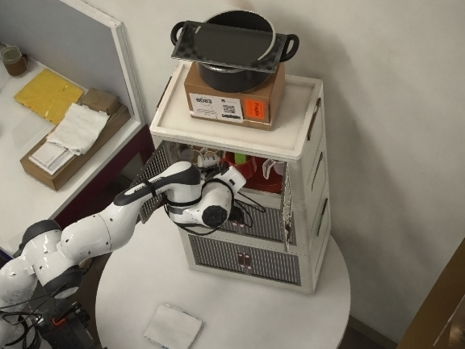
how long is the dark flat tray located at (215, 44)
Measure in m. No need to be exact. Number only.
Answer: 0.3
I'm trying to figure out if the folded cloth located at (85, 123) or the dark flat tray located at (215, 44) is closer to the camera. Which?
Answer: dark flat tray
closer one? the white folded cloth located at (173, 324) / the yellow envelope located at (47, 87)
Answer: white folded cloth
